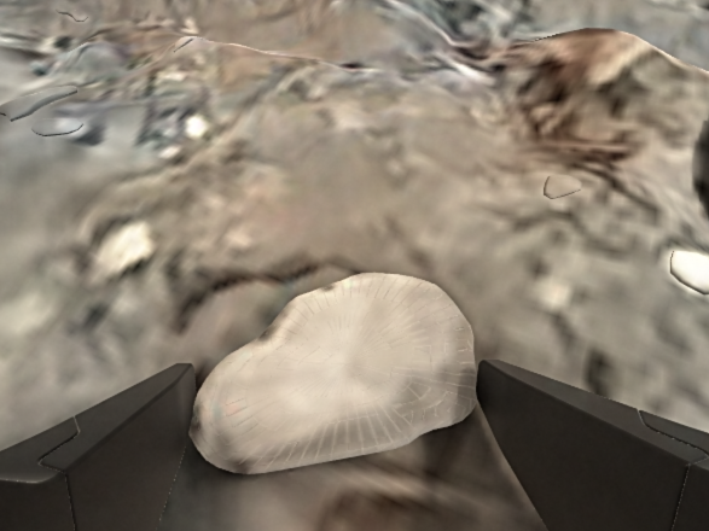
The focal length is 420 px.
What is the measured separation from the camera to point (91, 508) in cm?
5.5

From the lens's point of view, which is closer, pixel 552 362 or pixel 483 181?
pixel 552 362

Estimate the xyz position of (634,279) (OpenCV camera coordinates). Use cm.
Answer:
(7.7, 0.4, 13.4)

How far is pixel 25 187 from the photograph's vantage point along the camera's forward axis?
128 mm

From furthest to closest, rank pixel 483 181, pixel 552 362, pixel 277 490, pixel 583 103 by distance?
1. pixel 583 103
2. pixel 483 181
3. pixel 552 362
4. pixel 277 490

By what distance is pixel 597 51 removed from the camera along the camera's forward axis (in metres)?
0.19

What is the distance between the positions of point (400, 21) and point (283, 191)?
0.395ft

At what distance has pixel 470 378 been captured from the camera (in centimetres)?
11.4

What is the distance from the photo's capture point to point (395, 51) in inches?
8.28

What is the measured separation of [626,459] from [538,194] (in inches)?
3.94

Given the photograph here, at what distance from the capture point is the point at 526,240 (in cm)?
14.5

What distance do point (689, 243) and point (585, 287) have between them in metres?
0.03

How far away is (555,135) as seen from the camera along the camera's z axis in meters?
0.19

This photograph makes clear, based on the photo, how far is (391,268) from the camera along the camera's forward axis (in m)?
0.14

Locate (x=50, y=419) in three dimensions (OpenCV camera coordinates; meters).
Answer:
(-0.083, 0.042, 0.102)

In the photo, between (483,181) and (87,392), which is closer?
(87,392)

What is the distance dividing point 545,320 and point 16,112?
208mm
